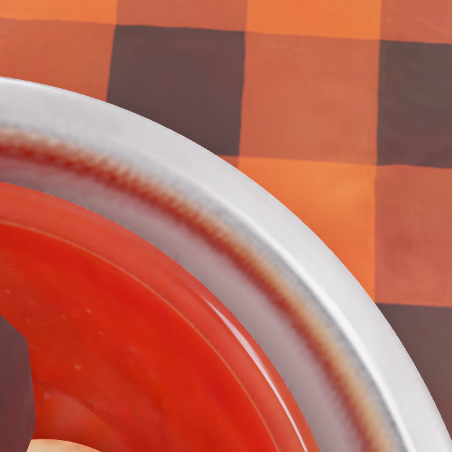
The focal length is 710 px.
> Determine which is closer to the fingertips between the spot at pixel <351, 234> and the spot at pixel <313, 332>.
The spot at pixel <313, 332>
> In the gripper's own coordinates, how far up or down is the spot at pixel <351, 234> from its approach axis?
Down by 1.1 inches
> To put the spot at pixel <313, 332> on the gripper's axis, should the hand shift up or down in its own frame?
Down
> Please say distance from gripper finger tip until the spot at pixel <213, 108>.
Around 5.6 inches
